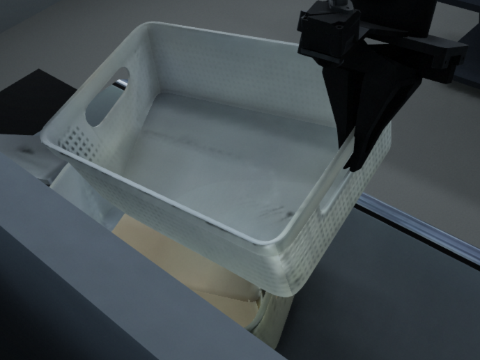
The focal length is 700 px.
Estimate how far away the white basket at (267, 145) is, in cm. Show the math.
Actual size ≈ 18.5 cm
Edges: (157, 231), (278, 40)
Size in the image = √((278 − 157)² + (231 − 40)²) = 226 px
Depth = focal length × actual size / size in the image = 700 × 18.5 / 226 = 57.3 cm
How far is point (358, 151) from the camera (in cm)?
47.8
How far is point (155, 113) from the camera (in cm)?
66.2
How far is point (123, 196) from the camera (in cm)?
52.6
